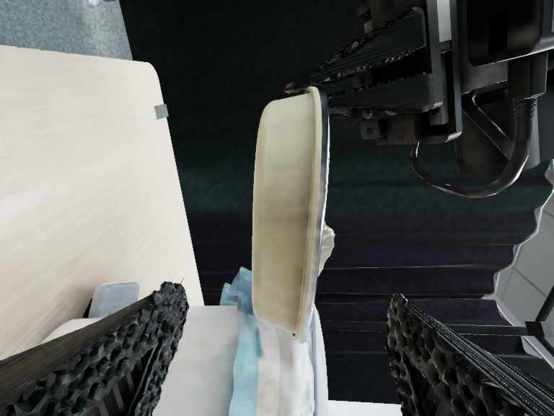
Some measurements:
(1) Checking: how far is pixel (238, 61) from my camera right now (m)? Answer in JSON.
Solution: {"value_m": 1.39}
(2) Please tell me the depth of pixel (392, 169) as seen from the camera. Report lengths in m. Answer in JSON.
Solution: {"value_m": 1.42}
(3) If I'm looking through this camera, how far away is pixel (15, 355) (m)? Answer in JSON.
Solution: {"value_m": 0.05}
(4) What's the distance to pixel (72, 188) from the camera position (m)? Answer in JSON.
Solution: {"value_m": 0.28}
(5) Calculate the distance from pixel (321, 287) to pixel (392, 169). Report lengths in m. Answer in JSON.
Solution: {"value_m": 0.90}
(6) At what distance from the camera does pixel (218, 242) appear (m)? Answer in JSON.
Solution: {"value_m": 1.66}
